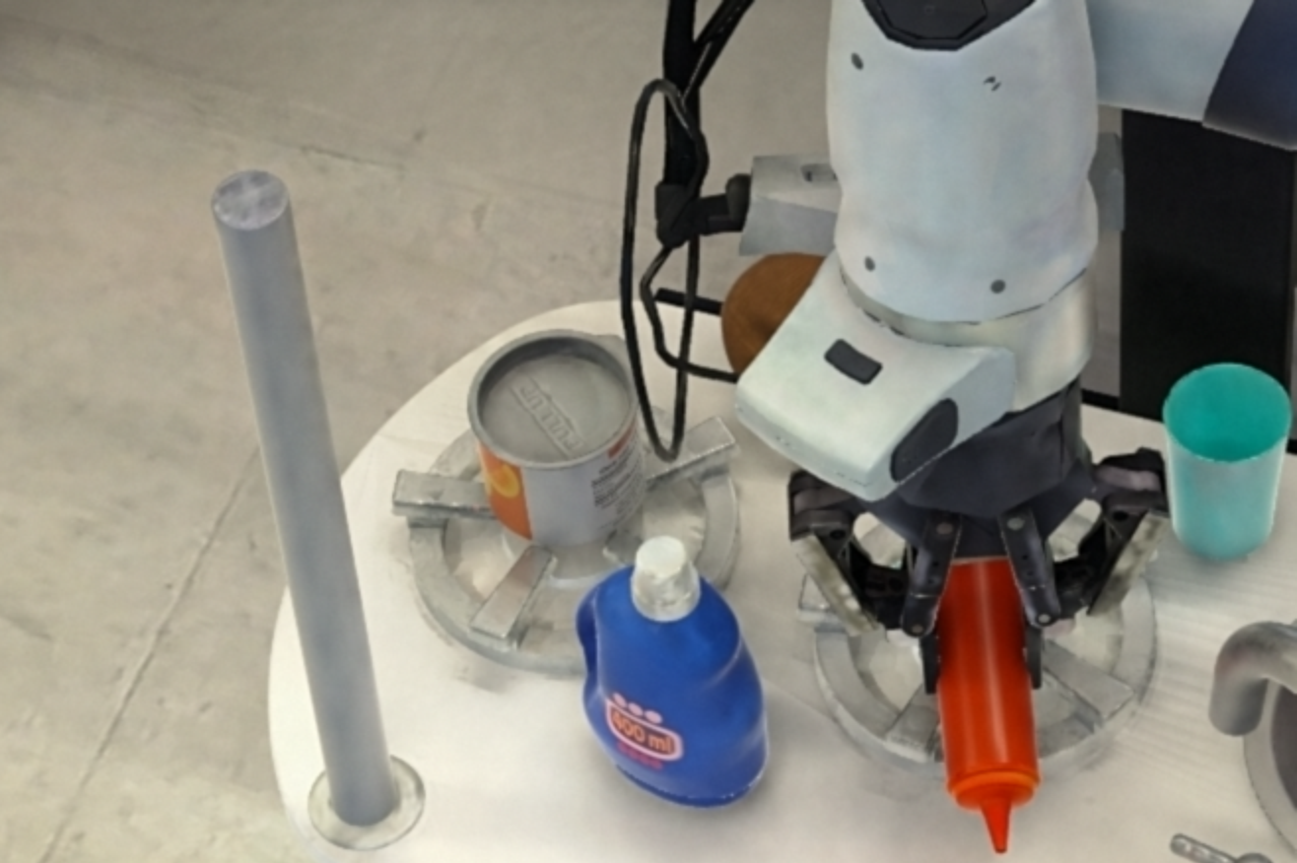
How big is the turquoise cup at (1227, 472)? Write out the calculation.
Real size ≈ 7.7 cm
Opposite edges: (1227, 365), (1227, 559)
Apparent size = 559 − 365 = 194 px
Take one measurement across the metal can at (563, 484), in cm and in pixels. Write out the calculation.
Real size ≈ 6.3 cm
Opposite edges: (487, 499), (646, 470)
Apparent size = √((646 − 487)² + (499 − 470)²) = 162 px
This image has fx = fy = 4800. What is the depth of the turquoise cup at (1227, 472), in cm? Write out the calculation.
Depth = focal length × real size / apparent size = 4800 × 7.7 / 194 = 190.5 cm
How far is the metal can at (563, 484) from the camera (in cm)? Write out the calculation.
Depth = focal length × real size / apparent size = 4800 × 6.3 / 162 = 186.7 cm
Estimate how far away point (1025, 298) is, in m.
1.58
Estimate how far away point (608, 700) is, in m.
1.78
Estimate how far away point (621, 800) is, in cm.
182.2
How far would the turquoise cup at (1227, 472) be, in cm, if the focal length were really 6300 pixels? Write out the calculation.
Depth = focal length × real size / apparent size = 6300 × 7.7 / 194 = 250.1 cm
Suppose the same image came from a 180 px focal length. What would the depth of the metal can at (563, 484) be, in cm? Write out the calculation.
Depth = focal length × real size / apparent size = 180 × 6.3 / 162 = 7.0 cm
